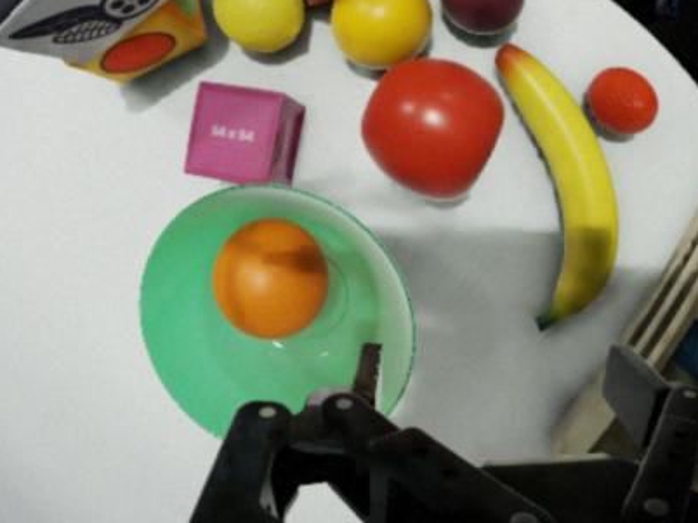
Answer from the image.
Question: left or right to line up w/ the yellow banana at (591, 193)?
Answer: right

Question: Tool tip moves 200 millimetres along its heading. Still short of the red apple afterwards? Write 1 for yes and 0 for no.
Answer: 0

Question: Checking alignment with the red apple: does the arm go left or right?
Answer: left

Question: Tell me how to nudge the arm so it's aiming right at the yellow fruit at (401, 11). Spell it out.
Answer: left: thirty-five millimetres, then up: one hundred forty-nine millimetres

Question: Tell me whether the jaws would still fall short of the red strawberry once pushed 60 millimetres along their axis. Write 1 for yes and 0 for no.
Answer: 1

